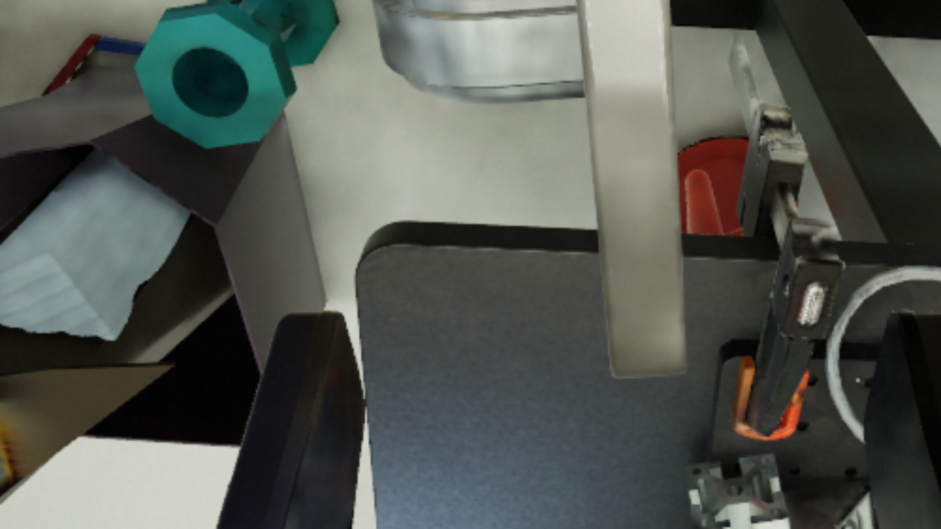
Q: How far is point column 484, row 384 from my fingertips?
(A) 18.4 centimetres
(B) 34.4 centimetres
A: (B) 34.4 centimetres
